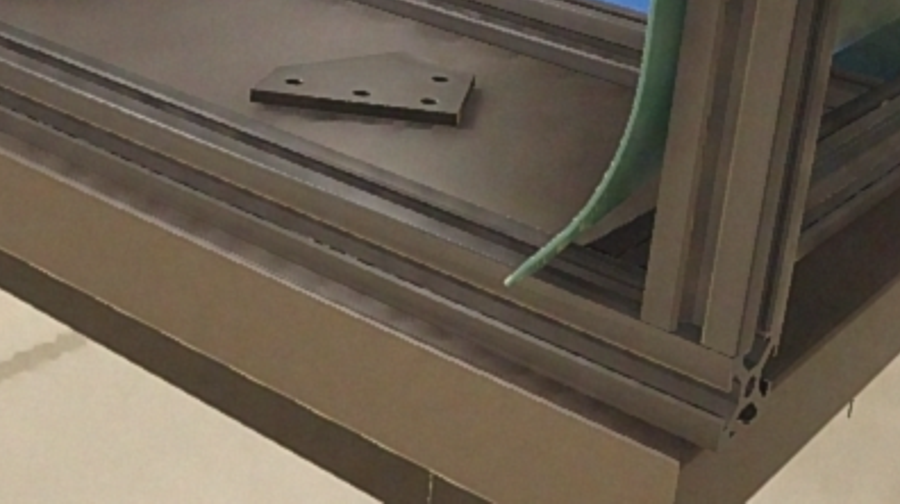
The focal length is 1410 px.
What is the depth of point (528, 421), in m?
0.270
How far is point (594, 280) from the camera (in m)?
0.279
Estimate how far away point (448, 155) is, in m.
0.378
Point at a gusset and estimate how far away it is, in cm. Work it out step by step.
Position in the image: (394, 78)
Opposite edges: (275, 70), (470, 93)
Size in the image = √((470 − 275)² + (93 − 70)²) = 196 px
Physical size ≈ 5.7 cm
Distance = focal length × physical size / size in the image = 1410 × 5.7 / 196 = 41.0 cm
